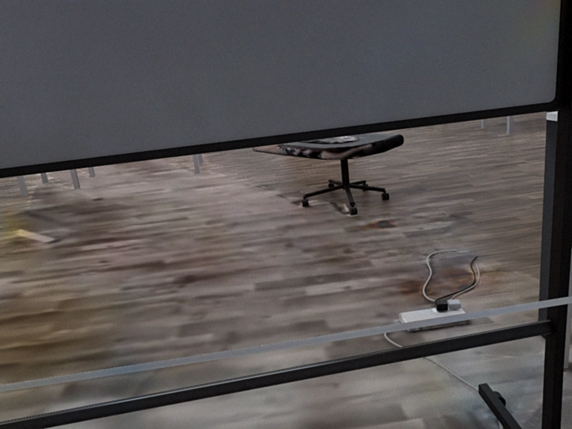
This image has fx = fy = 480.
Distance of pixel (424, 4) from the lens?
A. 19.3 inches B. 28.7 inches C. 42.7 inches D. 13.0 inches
B
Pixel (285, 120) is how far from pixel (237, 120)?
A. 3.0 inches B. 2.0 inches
A
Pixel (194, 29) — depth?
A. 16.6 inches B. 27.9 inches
B
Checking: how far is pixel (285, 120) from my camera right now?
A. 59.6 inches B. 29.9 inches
B
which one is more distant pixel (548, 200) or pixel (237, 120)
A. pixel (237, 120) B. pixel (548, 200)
B
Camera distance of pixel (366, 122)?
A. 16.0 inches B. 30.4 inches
B
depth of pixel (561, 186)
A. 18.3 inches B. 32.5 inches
B
